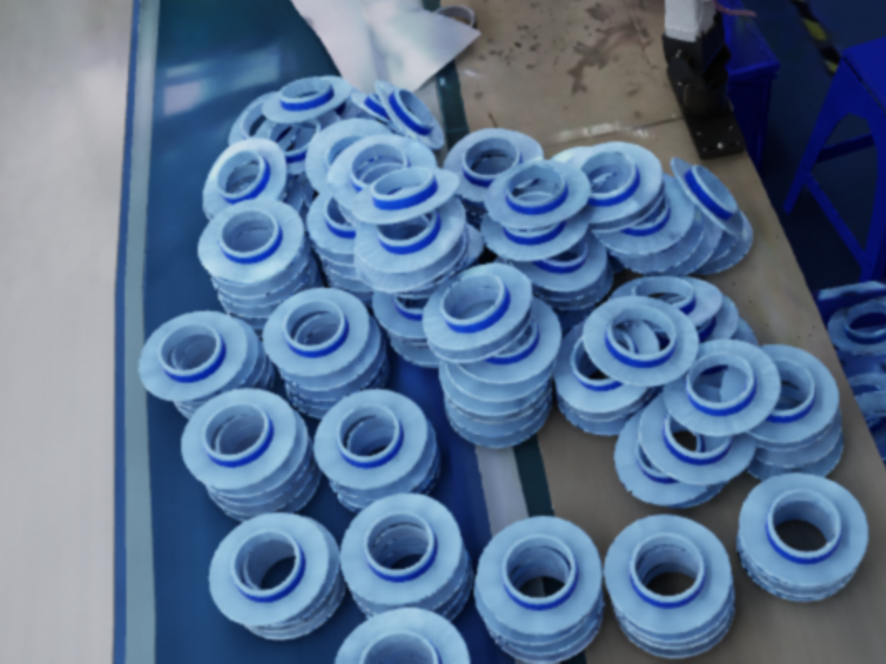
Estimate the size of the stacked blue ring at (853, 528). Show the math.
True size ≈ 13.4 cm
Edge pixels: (740, 530), (867, 530)
Apparent size = 867 − 740 = 127 px
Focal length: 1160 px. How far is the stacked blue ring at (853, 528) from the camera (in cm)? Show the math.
Depth = focal length × true size / apparent size = 1160 × 13.4 / 127 = 122.4 cm
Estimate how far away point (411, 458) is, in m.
1.343
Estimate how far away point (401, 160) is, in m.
1.535
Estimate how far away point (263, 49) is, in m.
1.908
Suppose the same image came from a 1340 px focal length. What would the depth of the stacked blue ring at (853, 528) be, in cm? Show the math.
Depth = focal length × true size / apparent size = 1340 × 13.4 / 127 = 141.4 cm
